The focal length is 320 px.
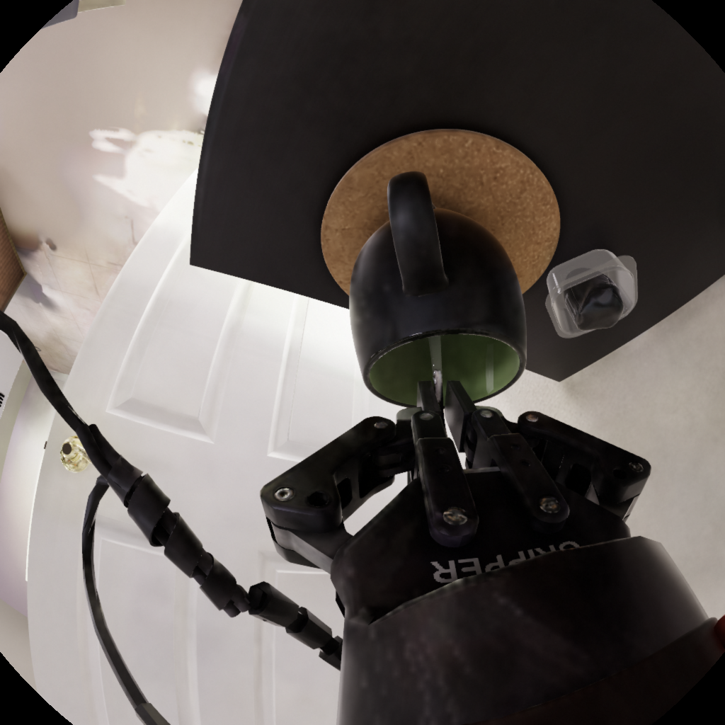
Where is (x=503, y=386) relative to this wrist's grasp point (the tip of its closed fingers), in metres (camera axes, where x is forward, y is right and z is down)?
(0.007, 0.042, -0.005)

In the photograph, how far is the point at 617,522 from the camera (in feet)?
0.20

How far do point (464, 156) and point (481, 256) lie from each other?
2.82 inches

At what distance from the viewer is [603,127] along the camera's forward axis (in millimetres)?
122

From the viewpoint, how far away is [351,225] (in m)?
0.20

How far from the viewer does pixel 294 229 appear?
0.22m

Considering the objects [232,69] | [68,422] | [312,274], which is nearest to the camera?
[68,422]

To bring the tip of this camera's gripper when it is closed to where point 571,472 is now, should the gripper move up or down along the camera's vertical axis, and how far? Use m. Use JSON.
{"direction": "down", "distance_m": 0.024}

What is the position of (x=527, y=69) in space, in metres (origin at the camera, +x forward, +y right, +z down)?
(0.105, 0.091, -0.161)

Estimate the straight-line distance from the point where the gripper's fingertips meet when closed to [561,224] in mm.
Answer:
170

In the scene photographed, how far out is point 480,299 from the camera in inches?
5.20

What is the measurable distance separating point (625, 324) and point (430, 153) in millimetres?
319

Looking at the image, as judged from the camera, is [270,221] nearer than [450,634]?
No

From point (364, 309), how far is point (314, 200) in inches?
3.92

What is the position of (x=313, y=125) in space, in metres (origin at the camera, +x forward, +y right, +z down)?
(0.150, -0.029, -0.138)

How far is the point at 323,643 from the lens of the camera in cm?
6.7

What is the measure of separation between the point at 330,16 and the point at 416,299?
157 millimetres

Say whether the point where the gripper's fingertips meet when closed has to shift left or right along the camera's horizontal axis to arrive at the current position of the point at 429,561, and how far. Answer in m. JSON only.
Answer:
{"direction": "left", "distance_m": 0.025}

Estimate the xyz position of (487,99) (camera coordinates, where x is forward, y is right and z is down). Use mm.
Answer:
(128, 71, -149)

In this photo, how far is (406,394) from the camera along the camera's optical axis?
20.2 cm

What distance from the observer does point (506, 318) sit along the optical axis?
134 millimetres

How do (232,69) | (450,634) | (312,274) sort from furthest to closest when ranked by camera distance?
(312,274) → (232,69) → (450,634)

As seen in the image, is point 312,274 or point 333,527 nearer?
point 333,527

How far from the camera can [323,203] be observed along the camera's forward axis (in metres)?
0.20

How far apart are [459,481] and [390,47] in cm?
19.6

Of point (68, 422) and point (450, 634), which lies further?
point (68, 422)

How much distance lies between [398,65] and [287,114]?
6.9cm
